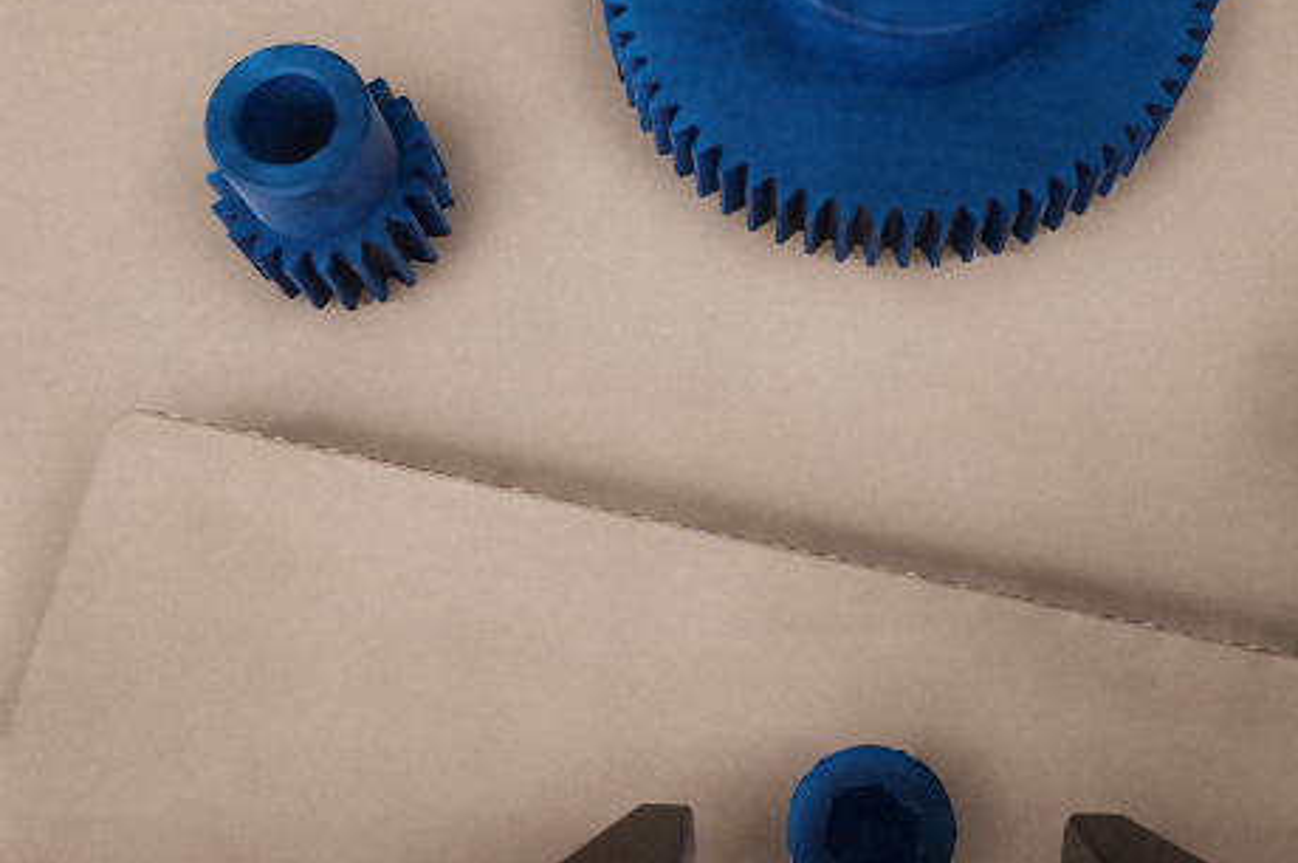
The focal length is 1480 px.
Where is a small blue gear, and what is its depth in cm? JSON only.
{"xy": [283, 181], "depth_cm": 13.3}
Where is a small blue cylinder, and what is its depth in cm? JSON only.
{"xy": [887, 830], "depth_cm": 11.5}
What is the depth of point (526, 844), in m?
0.126
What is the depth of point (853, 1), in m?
0.135
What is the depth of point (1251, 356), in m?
0.147
